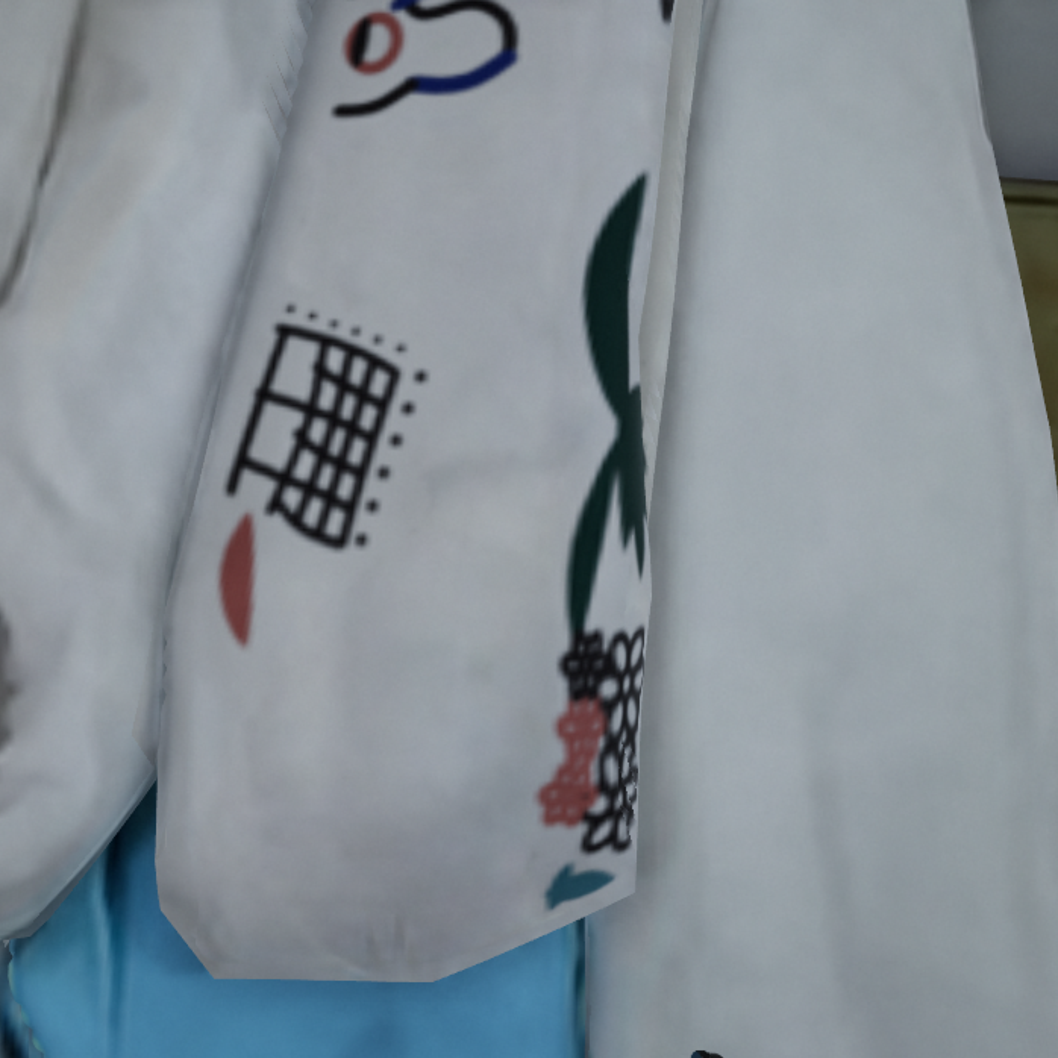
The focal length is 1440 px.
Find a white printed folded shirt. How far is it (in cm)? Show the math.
Pixel: (449, 200)
Opposite edges: (201, 469), (650, 504)
Apparent size = √((650 − 201)² + (504 − 469)²) = 450 px
Real size ≈ 6.3 cm
Depth = focal length × real size ÷ apparent size = 1440 × 6.3 ÷ 450 = 20.2 cm
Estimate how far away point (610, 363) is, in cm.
19.7
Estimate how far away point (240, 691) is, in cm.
17.7
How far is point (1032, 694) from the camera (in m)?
0.214
